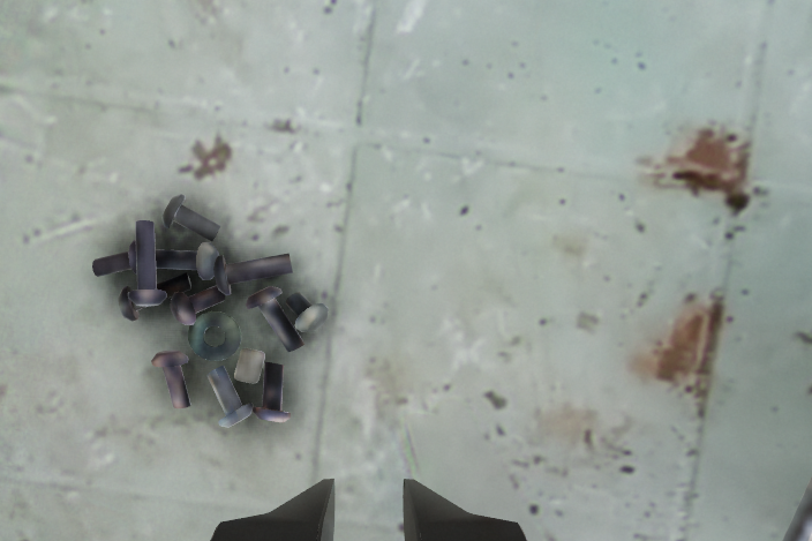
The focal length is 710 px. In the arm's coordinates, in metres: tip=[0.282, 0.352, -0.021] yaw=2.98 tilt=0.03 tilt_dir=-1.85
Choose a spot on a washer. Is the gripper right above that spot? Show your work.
Washer: at (198, 331)
Where the gripper would land: (368, 412)
Error right in the image ≈ -0.042 m
Error up in the image ≈ 0.022 m
Image right, in the arm's axes = (cos(yaw), sin(yaw)) = (cos(2.98), sin(2.98)) = (-0.987, 0.161)
Image up, in the arm's axes = (-sin(yaw), cos(yaw)) = (-0.161, -0.987)
Move = error right × image right + error up × image up = -0.042 × (-0.987, 0.161) + 0.022 × (-0.161, -0.987) = (0.038, -0.028) m
New position = tip + move = (0.282, 0.352) + (0.038, -0.028) = (0.320, 0.324) m
Length of the move = √(0.038² + (-0.028)²) = 0.047 m
Lined up (within 0.02 m)? 0.047 ≥ 0.02, so no
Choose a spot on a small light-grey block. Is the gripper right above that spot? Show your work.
Small light-grey block: at (253, 363)
Where the gripper would land: (368, 412)
Error right in the image ≈ -0.029 m
Error up in the image ≈ 0.014 m
Image right, in the arm's axes = (cos(yaw), sin(yaw)) = (cos(2.98), sin(2.98)) = (-0.987, 0.161)
Image up, in the arm's axes = (-sin(yaw), cos(yaw)) = (-0.161, -0.987)
Move = error right × image right + error up × image up = -0.029 × (-0.987, 0.161) + 0.014 × (-0.161, -0.987) = (0.026, -0.018) m
New position = tip + move = (0.282, 0.352) + (0.026, -0.018) = (0.308, 0.334) m
Length of the move = √(0.026² + (-0.018)²) = 0.032 m
Lined up (within 0.02 m)? 0.032 ≥ 0.02, so no
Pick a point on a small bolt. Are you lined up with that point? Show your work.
Small bolt: at (178, 399)
Where the gripper would land: (368, 412)
Error right in the image ≈ -0.047 m
Error up in the image ≈ 0.004 m
Image right, in the arm's axes = (cos(yaw), sin(yaw)) = (cos(2.98), sin(2.98)) = (-0.987, 0.161)
Image up, in the arm's axes = (-sin(yaw), cos(yaw)) = (-0.161, -0.987)
Move = error right × image right + error up × image up = -0.047 × (-0.987, 0.161) + 0.004 × (-0.161, -0.987) = (0.046, -0.012) m
New position = tip + move = (0.282, 0.352) + (0.046, -0.012) = (0.328, 0.340) m
Length of the move = √(0.046² + (-0.012)²) = 0.048 m
Lined up (within 0.02 m)? 0.048 ≥ 0.02, so no
